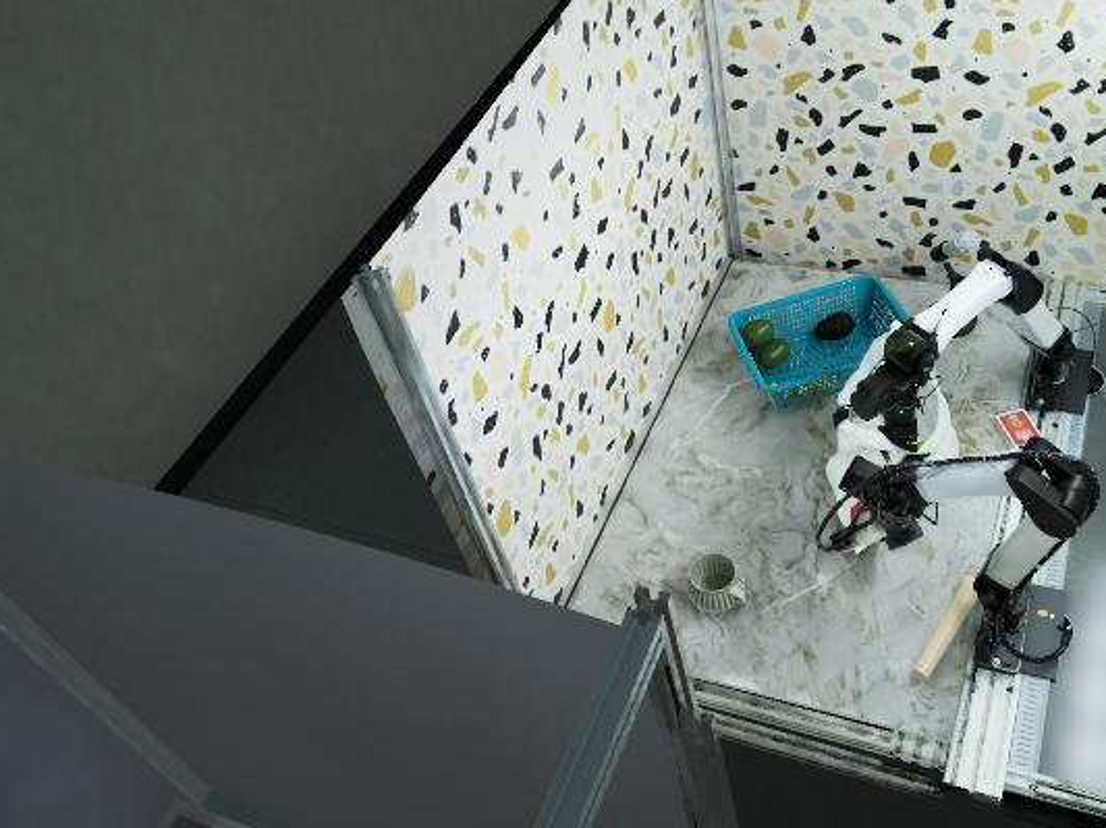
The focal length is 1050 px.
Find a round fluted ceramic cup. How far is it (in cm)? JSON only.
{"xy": [710, 582], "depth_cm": 197.6}
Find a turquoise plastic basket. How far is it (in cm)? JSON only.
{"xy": [820, 364], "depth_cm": 231.2}
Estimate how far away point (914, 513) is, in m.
1.73
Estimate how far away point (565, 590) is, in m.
2.04
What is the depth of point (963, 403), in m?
2.18
